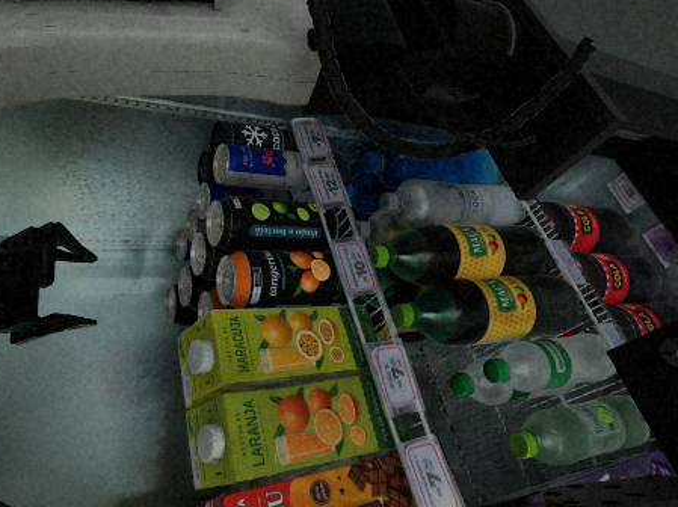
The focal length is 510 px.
the dark green soda bottles at (529, 294) measured width ... 87 millimeters
closer to viewer the white price tag at (366, 278) vs the dark green soda bottles at (529, 294) ... the white price tag
camera range to the green juice carton at (352, 427) ... 492 millimeters
depth to the chocolate drink price tag at (432, 477) ... 470 millimeters
